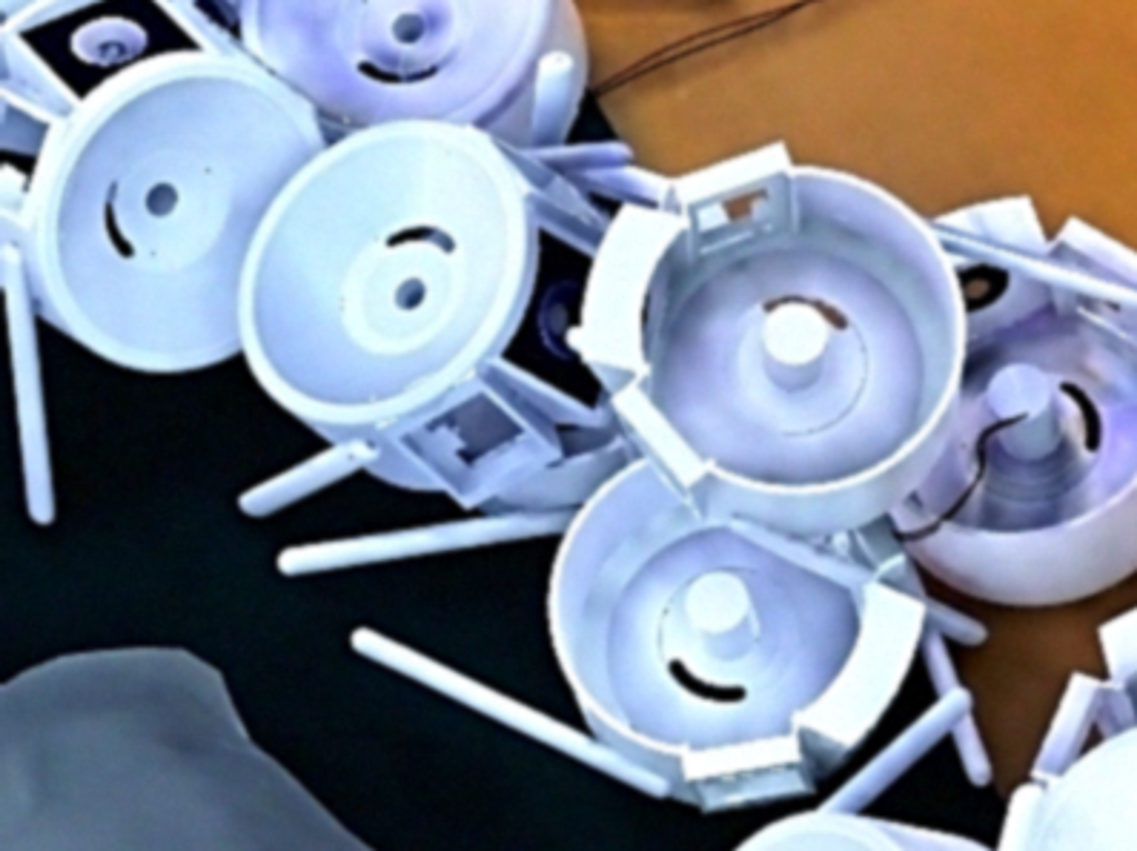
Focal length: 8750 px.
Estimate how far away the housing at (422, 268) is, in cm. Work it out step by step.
Actual size ~ 10.8 cm
Edges: (418, 120), (429, 489)
Size in the image = sqrt((429 - 418)**2 + (489 - 120)**2) = 369 px
Distance from the camera = focal length * actual size / size in the image = 8750 * 10.8 / 369 = 256.1 cm
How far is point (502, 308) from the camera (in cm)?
250.9
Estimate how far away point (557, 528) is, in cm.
258.1
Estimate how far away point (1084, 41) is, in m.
2.649
